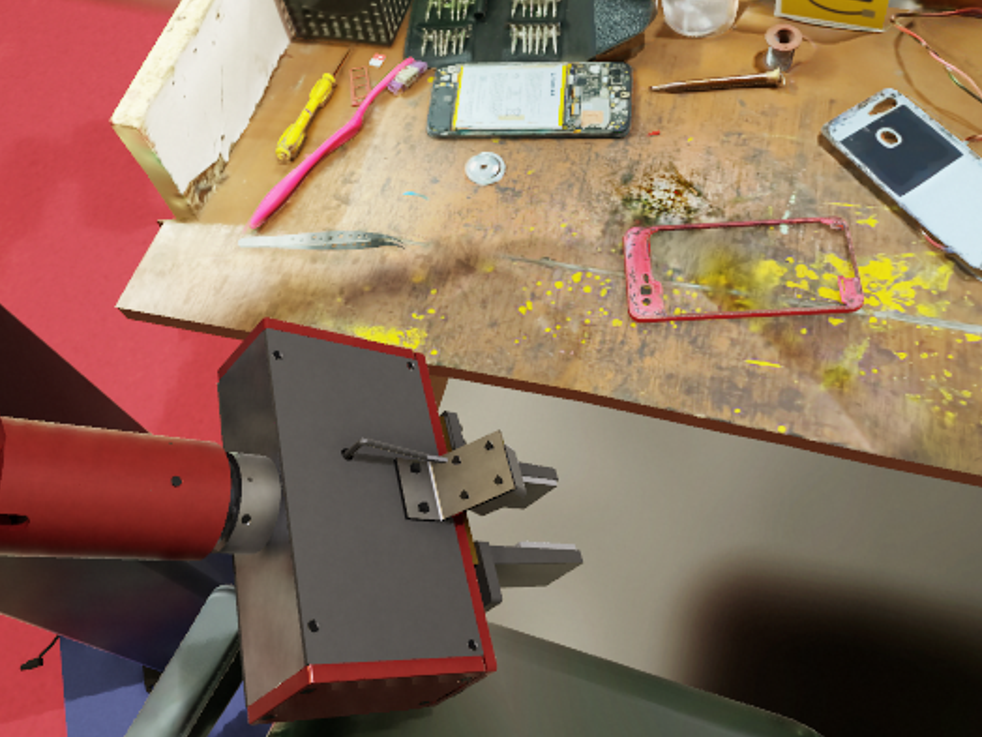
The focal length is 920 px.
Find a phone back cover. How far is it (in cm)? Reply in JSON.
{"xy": [967, 195], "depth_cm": 63.8}
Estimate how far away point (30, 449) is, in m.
0.28
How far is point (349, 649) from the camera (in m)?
0.32
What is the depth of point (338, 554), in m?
0.34
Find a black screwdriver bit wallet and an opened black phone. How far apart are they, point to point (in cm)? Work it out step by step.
Black screwdriver bit wallet: pixel (508, 8), depth ≈ 76.6 cm
Opened black phone: pixel (585, 115), depth ≈ 69.8 cm
Offset in the image plane ≈ 12.1 cm
Depth offset = 76.6 − 69.8 = 6.8 cm
Straight-line distance = √(offset in the image plane² + depth offset²) = √(12.1² + 6.8²) = 13.9 cm
